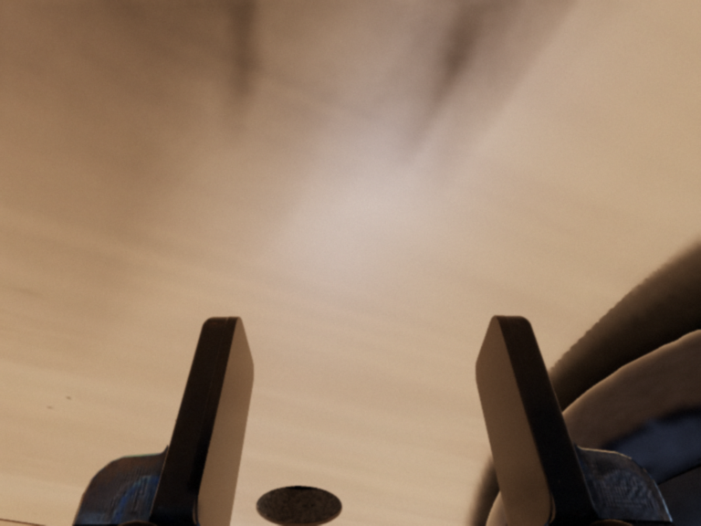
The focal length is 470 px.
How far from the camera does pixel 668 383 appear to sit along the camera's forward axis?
17.1 cm

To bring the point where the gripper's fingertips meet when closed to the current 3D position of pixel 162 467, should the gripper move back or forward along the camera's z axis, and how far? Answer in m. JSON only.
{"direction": "back", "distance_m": 0.029}

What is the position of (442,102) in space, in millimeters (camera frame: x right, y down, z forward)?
(27, -48, 140)

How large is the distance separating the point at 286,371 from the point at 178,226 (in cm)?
8.4

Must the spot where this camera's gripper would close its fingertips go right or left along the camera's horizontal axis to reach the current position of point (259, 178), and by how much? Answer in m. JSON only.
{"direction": "left", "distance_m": 0.033}

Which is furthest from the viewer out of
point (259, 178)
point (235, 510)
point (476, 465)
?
point (235, 510)

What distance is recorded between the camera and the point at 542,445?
7.3 centimetres

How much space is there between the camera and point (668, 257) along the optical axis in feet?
0.580

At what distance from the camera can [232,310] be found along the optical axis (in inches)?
7.39

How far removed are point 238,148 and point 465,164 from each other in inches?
2.86

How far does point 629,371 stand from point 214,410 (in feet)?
0.578

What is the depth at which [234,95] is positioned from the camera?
0.137 m

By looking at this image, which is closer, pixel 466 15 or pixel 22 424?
pixel 466 15

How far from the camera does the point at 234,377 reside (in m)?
0.088

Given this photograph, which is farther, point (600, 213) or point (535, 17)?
point (600, 213)

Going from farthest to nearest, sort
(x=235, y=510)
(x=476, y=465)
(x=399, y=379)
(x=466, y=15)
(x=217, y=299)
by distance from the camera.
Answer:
(x=235, y=510) > (x=476, y=465) > (x=399, y=379) > (x=217, y=299) > (x=466, y=15)

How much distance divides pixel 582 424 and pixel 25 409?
25.3 cm

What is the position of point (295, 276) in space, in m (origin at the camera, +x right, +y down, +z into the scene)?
(-0.021, 0.005, 0.178)

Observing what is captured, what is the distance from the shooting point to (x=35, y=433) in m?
0.234

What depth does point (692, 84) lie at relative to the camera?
0.138 metres

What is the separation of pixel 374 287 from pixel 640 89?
0.107 metres

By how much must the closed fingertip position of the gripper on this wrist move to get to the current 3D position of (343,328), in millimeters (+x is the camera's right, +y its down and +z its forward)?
(-6, 13, 93)

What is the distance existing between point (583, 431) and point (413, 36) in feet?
0.547

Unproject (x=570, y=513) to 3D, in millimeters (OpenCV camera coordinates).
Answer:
(31, 36, 67)

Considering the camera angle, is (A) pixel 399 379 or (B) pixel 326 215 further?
(A) pixel 399 379

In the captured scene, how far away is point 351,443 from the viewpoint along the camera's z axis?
246mm

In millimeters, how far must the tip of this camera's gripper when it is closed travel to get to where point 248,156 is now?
76
